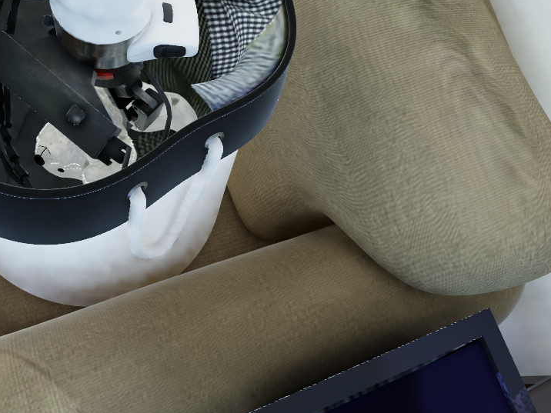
Question: What is the depth value of the spot at pixel (81,332)? No need to be exact.
Answer: Around 30 inches.

Question: Could you estimate how far the spot at pixel (193,292) is from the camera? No need to be exact.
Answer: Maybe 32 inches.

Question: So how far away from us is the spot at pixel (542,192) in this picture? No need to be exact.
Answer: Around 28 inches.

Question: What distance separates the spot at pixel (12,130) from the camera? No need to be exact.
Answer: About 38 inches.

Question: For this image, determine the depth of the spot at pixel (505,99). No need to be exact.
Answer: 30 inches.

Question: Find the depth of the spot at pixel (166,321). No need to be exact.
Answer: The spot at pixel (166,321) sits about 30 inches away.

